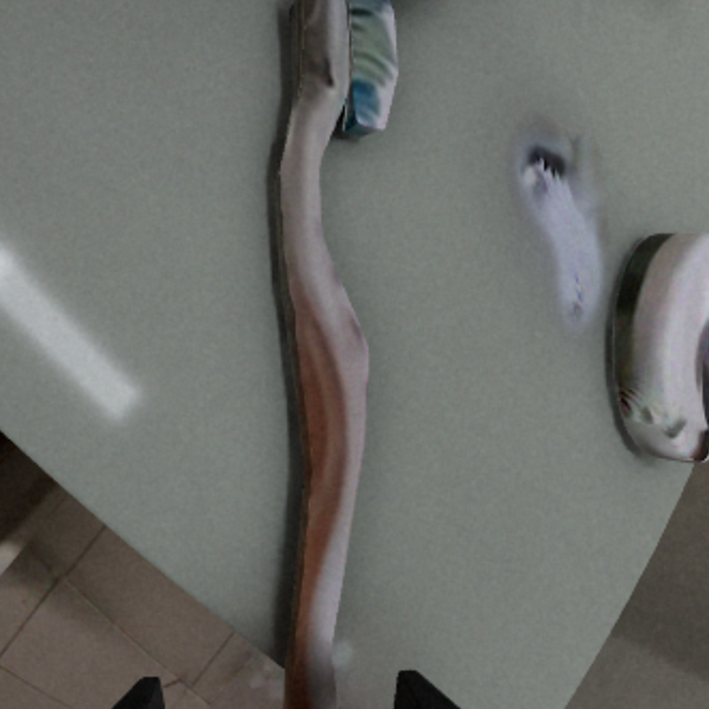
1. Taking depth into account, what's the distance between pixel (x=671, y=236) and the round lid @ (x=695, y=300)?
2.5 cm
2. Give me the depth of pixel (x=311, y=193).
11.2 cm
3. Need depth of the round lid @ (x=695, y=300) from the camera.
16.9 cm
